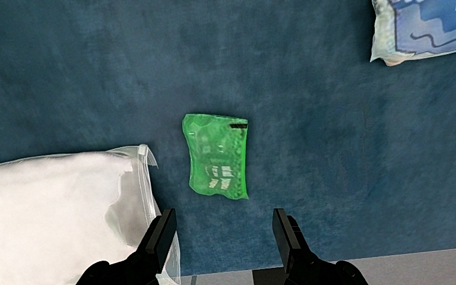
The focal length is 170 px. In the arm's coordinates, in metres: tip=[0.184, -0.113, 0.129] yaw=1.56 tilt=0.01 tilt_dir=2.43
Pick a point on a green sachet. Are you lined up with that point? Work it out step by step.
Green sachet: at (211, 174)
Going straight down, the gripper lands at: (225, 181)
Gap right in the image: about -0.014 m
Gap up in the image: about 0.009 m
Image right, in the arm's axes = (cos(yaw), sin(yaw)) = (cos(1.56), sin(1.56)) = (0.011, 1.000)
Image up, in the arm's axes = (-sin(yaw), cos(yaw)) = (-1.000, 0.011)
Move = gap right * image right + gap up * image up = -0.014 * (0.011, 1.000) + 0.009 * (-1.000, 0.011) = (-0.009, -0.014) m
Target = tip + move = (0.184, -0.113) + (-0.009, -0.014) = (0.175, -0.127) m
Distance to move = sqrt((-0.009)^2 + (-0.014)^2) = 0.017 m
Lined up (within 0.02 m)? 0.017 < 0.02, so yes
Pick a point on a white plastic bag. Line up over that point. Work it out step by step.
White plastic bag: at (133, 214)
Going straight down, the gripper lands at: (225, 181)
Gap right in the image: about -0.094 m
Gap up in the image: about -0.024 m
Image right, in the arm's axes = (cos(yaw), sin(yaw)) = (cos(1.56), sin(1.56)) = (0.011, 1.000)
Image up, in the arm's axes = (-sin(yaw), cos(yaw)) = (-1.000, 0.011)
Move = gap right * image right + gap up * image up = -0.094 * (0.011, 1.000) + (-0.024) * (-1.000, 0.011) = (0.023, -0.094) m
Target = tip + move = (0.184, -0.113) + (0.023, -0.094) = (0.207, -0.207) m
Distance to move = sqrt(0.023^2 + (-0.094)^2) = 0.097 m
Already lined up (within 0.02 m)? 0.097 >= 0.02, so no
